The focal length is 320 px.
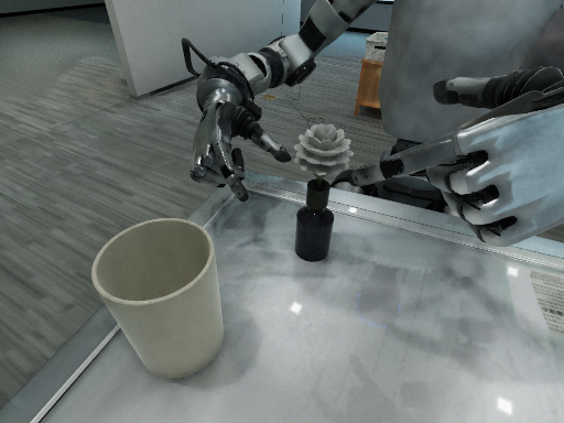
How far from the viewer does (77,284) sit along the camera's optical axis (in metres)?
1.369

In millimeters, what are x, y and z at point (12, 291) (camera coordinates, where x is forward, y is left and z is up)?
(1336, 1124, -333)

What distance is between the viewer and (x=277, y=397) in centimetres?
26.3

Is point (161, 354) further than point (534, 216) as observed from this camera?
Yes

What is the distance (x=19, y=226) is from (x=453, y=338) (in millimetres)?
2026

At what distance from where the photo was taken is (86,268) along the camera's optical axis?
56.73 inches

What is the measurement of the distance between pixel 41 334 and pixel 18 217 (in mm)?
837

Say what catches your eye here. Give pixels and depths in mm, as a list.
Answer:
- dark bottle (310,249): 364 mm
- cup (185,312): 220 mm
- artificial flower (332,153): 283 mm

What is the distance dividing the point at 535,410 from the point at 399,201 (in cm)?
44.6

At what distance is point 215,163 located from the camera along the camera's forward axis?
344 mm

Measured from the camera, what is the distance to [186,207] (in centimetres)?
179.6

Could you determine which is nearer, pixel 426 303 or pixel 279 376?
pixel 279 376

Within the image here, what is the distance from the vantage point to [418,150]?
0.564ft

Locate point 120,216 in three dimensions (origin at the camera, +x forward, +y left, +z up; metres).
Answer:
(1.725, 0.869, -0.027)

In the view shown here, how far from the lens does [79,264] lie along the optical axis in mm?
1455

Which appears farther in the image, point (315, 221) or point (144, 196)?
point (144, 196)

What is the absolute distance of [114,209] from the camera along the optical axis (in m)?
1.768

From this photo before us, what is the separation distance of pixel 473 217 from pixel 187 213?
1.702 metres
